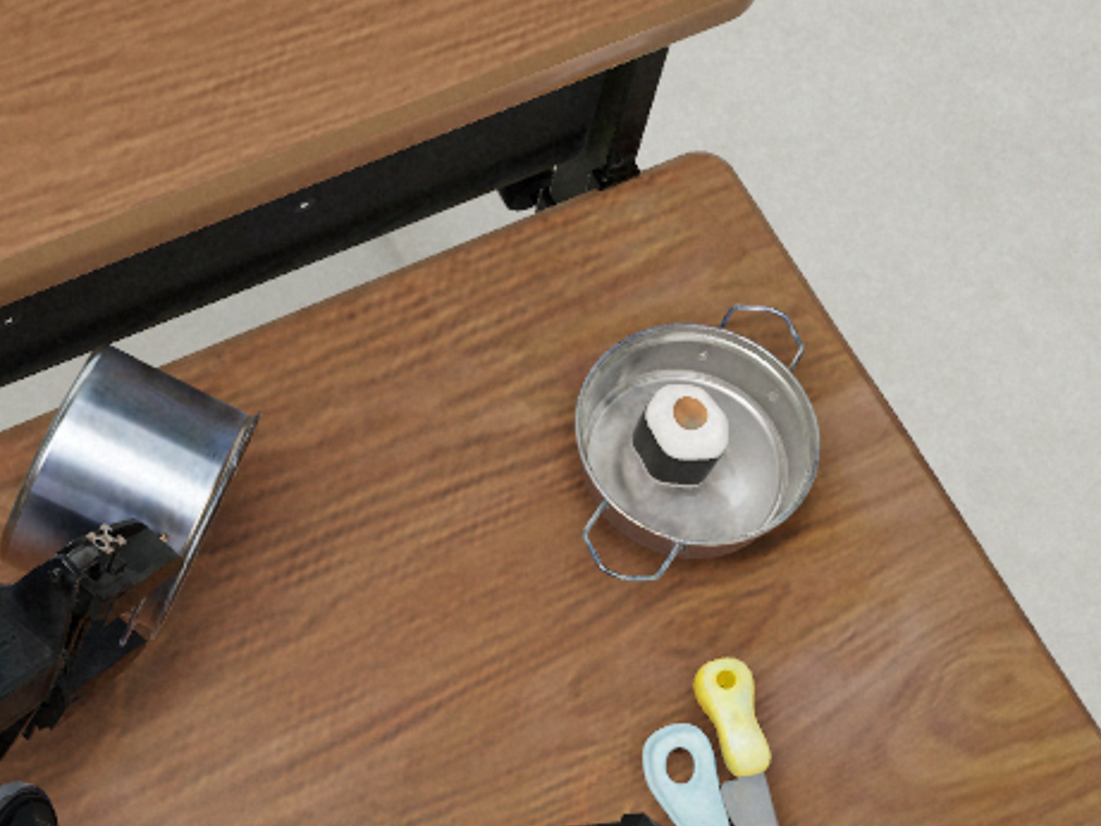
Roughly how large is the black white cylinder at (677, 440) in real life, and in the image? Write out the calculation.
Real size ≈ 4.2 cm
Edge pixels: (653, 479), (707, 394)
Size in pixels = √((707 - 653)² + (479 - 394)²) = 101 px
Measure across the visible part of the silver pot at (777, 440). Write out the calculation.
Real size ≈ 10.1 cm
Edge pixels: (580, 464), (816, 420)
Size in pixels = √((816 - 580)² + (464 - 420)²) = 240 px
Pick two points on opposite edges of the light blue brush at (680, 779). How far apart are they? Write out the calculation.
Real size ≈ 2.8 cm
Edge pixels: (649, 787), (716, 772)
Size in pixels = √((716 - 649)² + (787 - 772)²) = 69 px
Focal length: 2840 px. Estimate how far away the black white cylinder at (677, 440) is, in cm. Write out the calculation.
Distance from the camera = focal length × real size / size in pixels = 2840 × 4.2 / 101 = 118.1 cm
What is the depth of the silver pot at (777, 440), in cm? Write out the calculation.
Distance from the camera = focal length × real size / size in pixels = 2840 × 10.1 / 240 = 119.5 cm
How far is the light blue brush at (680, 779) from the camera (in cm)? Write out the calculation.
Distance from the camera = focal length × real size / size in pixels = 2840 × 2.8 / 69 = 115.2 cm
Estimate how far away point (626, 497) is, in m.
1.173
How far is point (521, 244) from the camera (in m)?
1.226
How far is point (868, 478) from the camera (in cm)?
119.2
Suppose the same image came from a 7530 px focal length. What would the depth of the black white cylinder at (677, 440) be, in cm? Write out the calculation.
Distance from the camera = focal length × real size / size in pixels = 7530 × 4.2 / 101 = 313.1 cm
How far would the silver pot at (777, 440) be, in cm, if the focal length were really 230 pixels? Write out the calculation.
Distance from the camera = focal length × real size / size in pixels = 230 × 10.1 / 240 = 9.7 cm
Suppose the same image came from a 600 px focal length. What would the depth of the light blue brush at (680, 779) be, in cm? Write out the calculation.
Distance from the camera = focal length × real size / size in pixels = 600 × 2.8 / 69 = 24.3 cm
